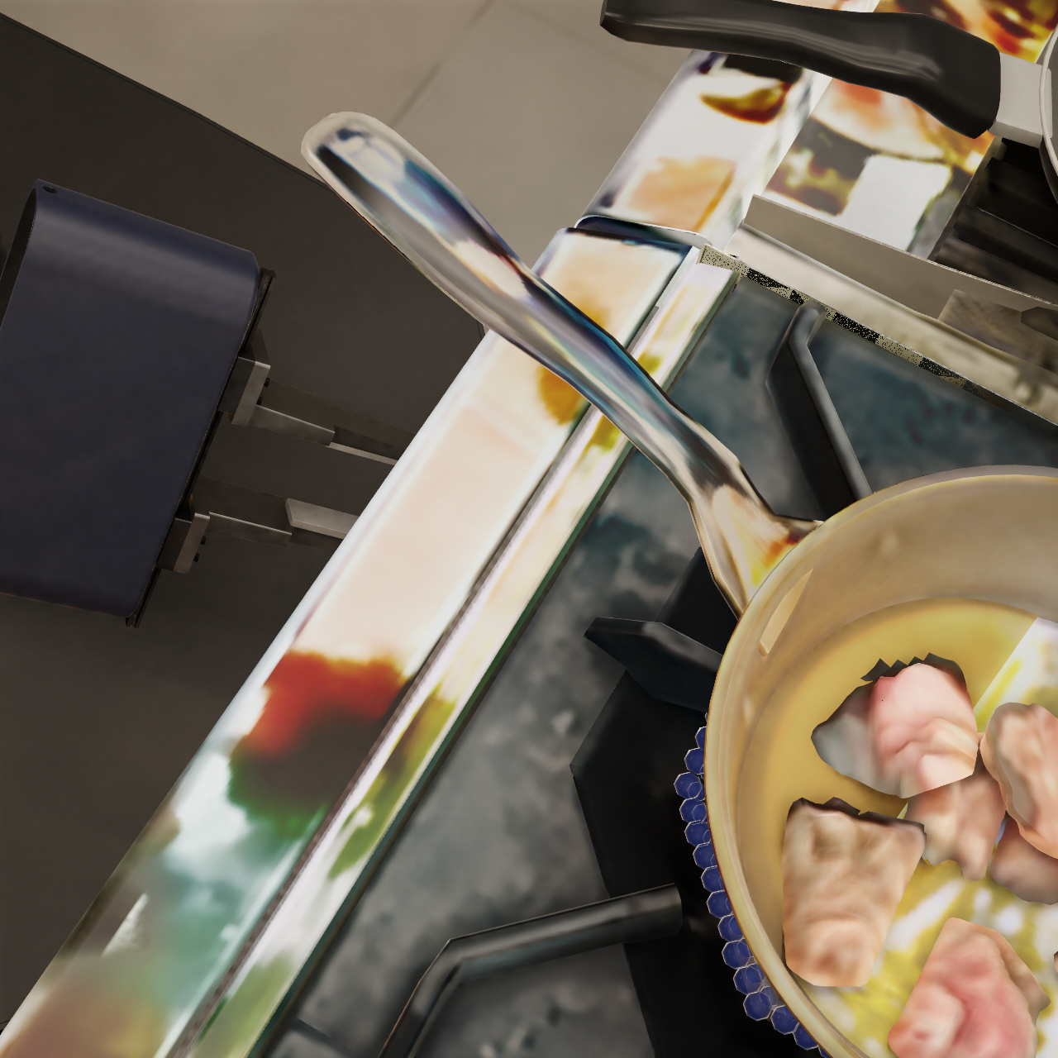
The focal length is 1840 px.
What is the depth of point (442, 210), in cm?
51.7
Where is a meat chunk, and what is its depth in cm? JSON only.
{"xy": [831, 882], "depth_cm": 51.6}
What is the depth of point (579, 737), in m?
0.574
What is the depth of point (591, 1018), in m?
0.536
